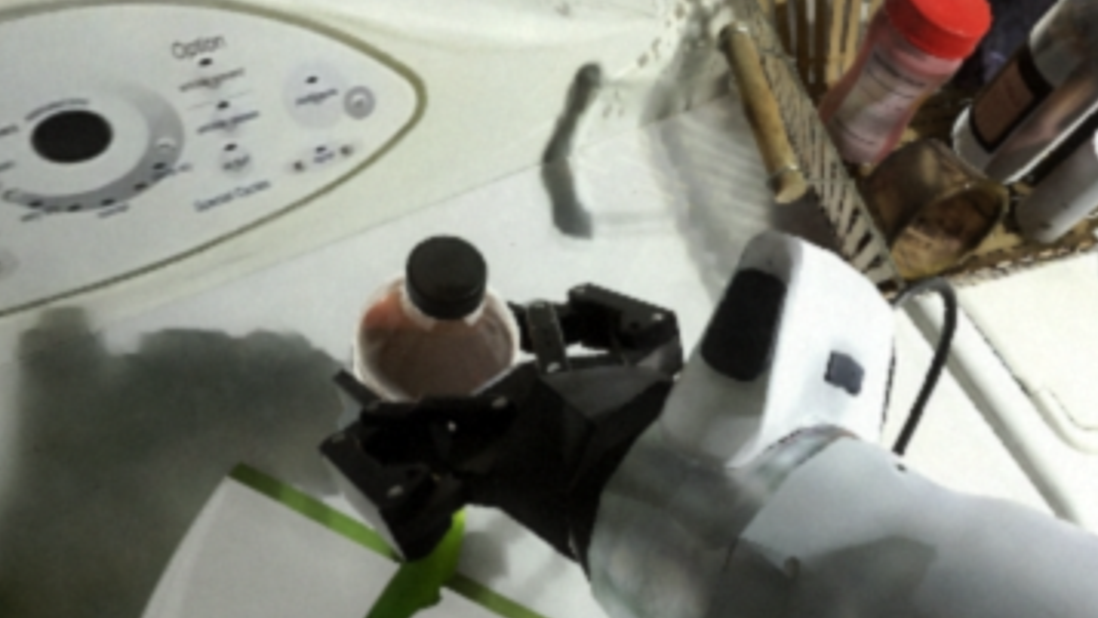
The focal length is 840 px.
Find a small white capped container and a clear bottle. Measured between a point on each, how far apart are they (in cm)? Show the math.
Small white capped container: pixel (1087, 189), depth ≈ 59.3 cm
Clear bottle: pixel (1041, 87), depth ≈ 58.0 cm
Offset in the image plane ≈ 7.6 cm
Depth offset = 59.3 − 58.0 = 1.3 cm
Total distance = √(offset in the image plane² + depth offset²) = √(7.6² + 1.3²) = 7.7 cm
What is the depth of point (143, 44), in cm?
39.8
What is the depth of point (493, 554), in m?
0.487
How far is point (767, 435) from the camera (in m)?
0.218
